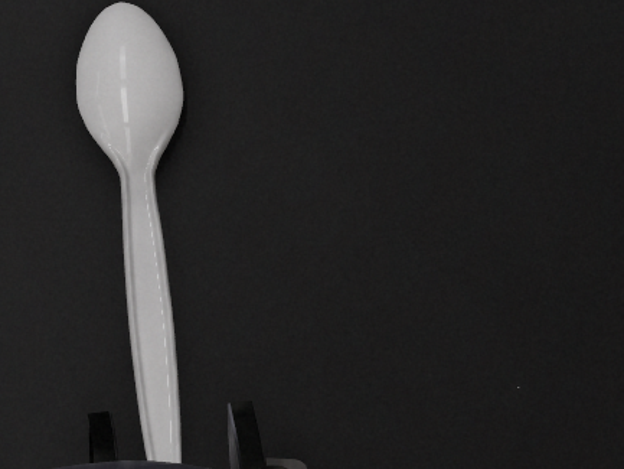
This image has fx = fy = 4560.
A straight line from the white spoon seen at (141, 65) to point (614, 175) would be fourteen centimetres long.
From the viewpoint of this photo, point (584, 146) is one hundred thirty-five centimetres away.
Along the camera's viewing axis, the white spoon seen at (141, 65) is one hundred thirty-four centimetres out.
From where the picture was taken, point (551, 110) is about one hundred thirty-five centimetres away.
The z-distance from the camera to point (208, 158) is one hundred thirty-four centimetres.
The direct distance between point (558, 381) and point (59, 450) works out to fifteen centimetres.
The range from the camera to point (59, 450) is one hundred thirty-one centimetres.
